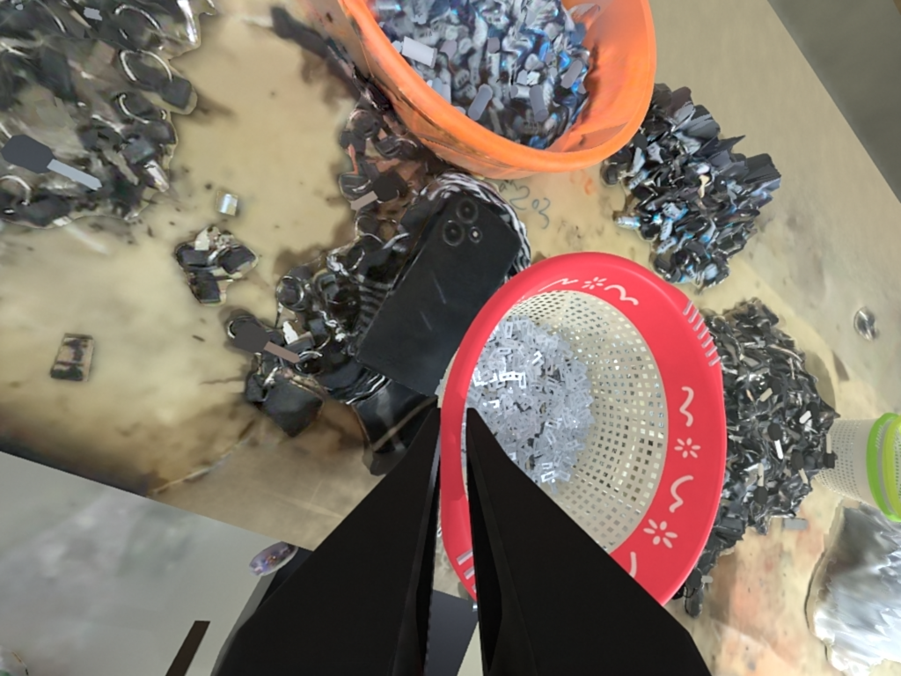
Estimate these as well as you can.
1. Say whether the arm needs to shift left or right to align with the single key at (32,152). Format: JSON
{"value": "left"}
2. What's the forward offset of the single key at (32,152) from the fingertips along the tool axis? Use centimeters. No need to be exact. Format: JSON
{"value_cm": 14}
